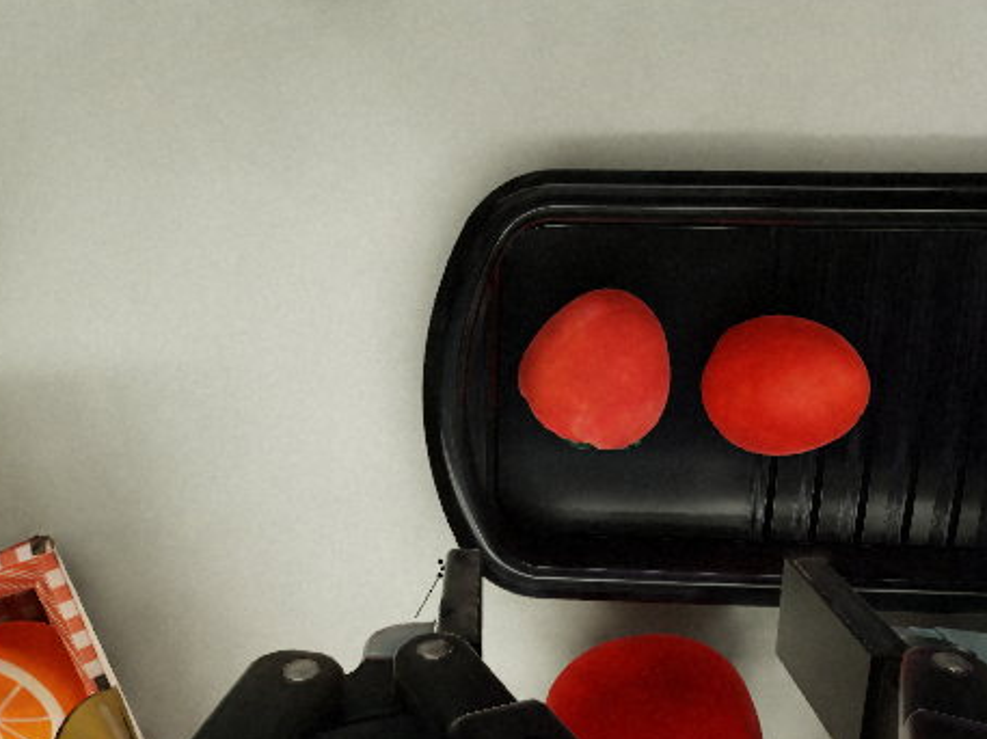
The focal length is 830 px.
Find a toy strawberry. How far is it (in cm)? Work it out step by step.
Position in the image: (595, 392)
Edge pixels: (557, 436), (645, 304)
Span in pixels = sqrt((645 - 557)^2 + (436 - 304)^2) = 159 px
Physical span: about 5.2 cm
Depth = focal length * physical span / span in pixels = 830 * 5.2 / 159 = 27.1 cm
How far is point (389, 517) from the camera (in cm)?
33.7
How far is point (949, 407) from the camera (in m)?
0.311
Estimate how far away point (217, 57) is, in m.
0.306
